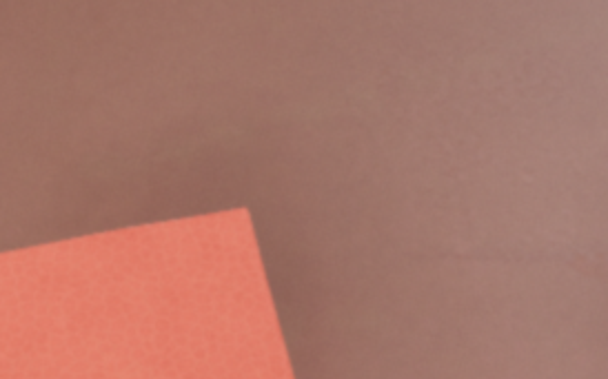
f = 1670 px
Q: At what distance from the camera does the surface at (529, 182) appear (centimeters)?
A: 45.2
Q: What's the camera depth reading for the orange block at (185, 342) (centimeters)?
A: 33.9
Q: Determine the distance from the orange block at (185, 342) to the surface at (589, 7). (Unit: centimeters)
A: 21.6
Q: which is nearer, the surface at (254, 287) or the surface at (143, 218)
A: surface at (254, 287)
